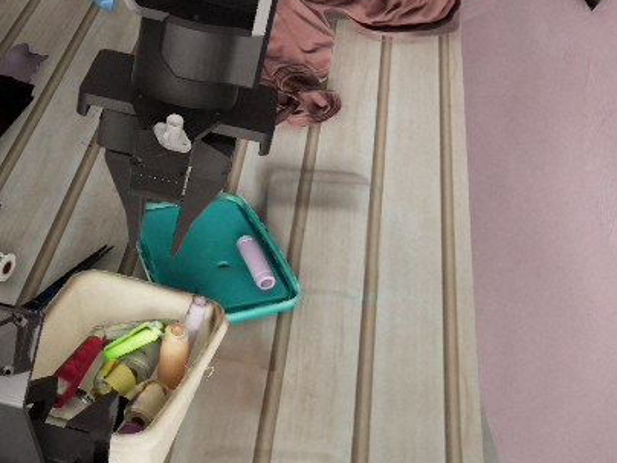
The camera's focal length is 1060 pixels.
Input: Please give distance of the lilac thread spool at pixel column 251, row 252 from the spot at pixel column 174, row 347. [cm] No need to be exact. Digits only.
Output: 12
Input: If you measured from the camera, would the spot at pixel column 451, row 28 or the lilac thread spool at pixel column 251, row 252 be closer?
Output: lilac thread spool at pixel column 251, row 252
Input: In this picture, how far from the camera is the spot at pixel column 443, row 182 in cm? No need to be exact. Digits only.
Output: 86
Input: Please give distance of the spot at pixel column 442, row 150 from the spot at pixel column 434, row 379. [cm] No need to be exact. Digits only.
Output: 27
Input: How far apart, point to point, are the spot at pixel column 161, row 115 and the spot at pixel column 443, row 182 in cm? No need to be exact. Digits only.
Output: 38
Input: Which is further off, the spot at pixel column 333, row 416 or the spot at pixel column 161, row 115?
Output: spot at pixel column 333, row 416
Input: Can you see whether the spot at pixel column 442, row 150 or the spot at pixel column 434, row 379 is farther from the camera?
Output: spot at pixel column 442, row 150
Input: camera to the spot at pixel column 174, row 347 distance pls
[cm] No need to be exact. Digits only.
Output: 62
